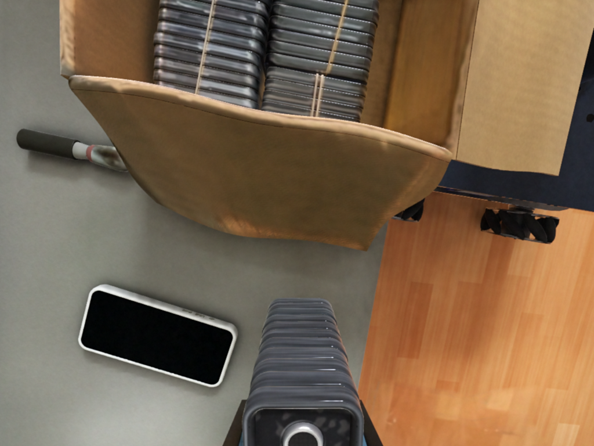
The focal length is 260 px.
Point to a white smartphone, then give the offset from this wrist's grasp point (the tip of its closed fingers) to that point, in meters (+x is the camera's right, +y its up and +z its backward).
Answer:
(113, 309), offset (-0.206, 0.013, -0.145)

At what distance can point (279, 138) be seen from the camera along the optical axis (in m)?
0.155

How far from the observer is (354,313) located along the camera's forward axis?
0.300 metres

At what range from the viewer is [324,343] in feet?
0.465

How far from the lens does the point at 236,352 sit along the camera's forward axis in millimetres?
306

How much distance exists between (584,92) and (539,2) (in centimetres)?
40.8

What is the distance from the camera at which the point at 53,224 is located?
28.3 centimetres

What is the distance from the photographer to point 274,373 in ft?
0.391

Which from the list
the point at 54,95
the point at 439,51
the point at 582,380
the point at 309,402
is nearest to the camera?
the point at 309,402

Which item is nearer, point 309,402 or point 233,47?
point 309,402

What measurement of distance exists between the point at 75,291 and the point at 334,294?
0.299 metres

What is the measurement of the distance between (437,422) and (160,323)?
3.055ft

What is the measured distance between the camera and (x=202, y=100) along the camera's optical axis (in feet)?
0.473

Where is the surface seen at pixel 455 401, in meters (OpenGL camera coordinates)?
(0.486, -0.549, -0.787)

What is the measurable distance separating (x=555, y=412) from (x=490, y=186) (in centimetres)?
88.5

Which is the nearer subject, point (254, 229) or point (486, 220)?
point (254, 229)

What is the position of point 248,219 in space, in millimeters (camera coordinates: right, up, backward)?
(-41, 3, -218)

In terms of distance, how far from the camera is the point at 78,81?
14.5 cm
